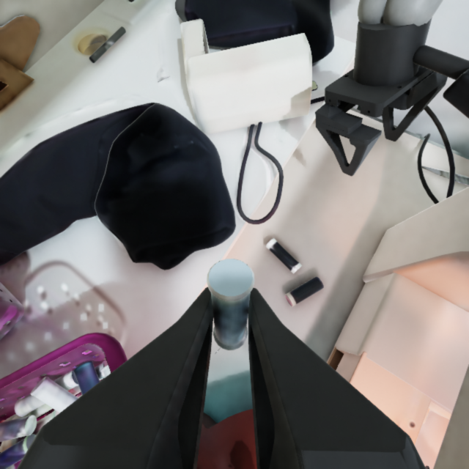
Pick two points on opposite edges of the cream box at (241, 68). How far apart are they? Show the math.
Real span ≈ 15.8 cm
Edge pixels: (186, 80), (311, 55)
Apparent span = √((311 − 186)² + (80 − 55)²) = 127 px
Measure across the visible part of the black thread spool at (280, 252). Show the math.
Real span ≈ 5.7 cm
Edge pixels: (269, 241), (297, 269)
Apparent span = √((297 − 269)² + (269 − 241)²) = 40 px
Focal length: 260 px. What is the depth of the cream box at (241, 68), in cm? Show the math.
Depth = focal length × real span ÷ apparent span = 260 × 15.8 ÷ 127 = 32.3 cm
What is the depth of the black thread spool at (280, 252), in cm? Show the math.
Depth = focal length × real span ÷ apparent span = 260 × 5.7 ÷ 40 = 37.0 cm
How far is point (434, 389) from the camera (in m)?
0.269
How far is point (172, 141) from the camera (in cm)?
33.1
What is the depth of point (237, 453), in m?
0.271
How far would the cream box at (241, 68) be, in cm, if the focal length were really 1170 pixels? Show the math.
Depth = focal length × real span ÷ apparent span = 1170 × 15.8 ÷ 127 = 145.6 cm
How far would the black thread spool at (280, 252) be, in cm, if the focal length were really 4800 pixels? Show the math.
Depth = focal length × real span ÷ apparent span = 4800 × 5.7 ÷ 40 = 684.0 cm
